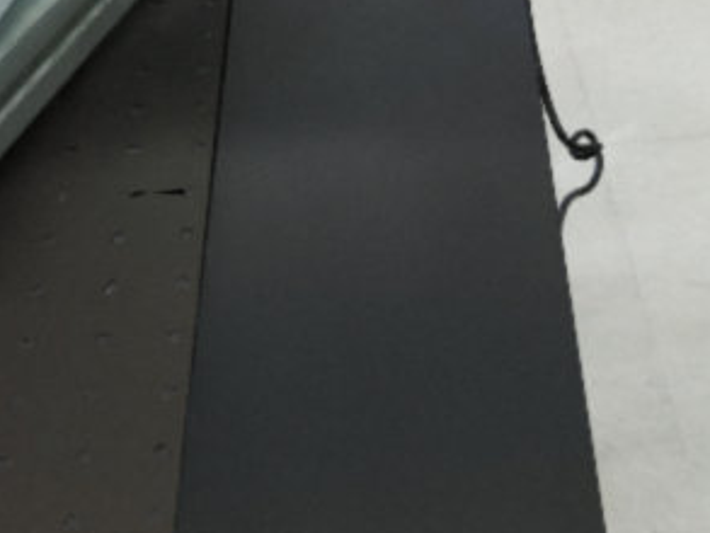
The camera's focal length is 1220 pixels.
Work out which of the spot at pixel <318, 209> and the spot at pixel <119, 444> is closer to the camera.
The spot at pixel <119, 444>
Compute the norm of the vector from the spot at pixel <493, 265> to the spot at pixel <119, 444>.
~15.2 centimetres
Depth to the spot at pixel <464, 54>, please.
~57.1 centimetres
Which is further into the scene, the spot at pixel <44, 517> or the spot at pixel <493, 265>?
The spot at pixel <493, 265>
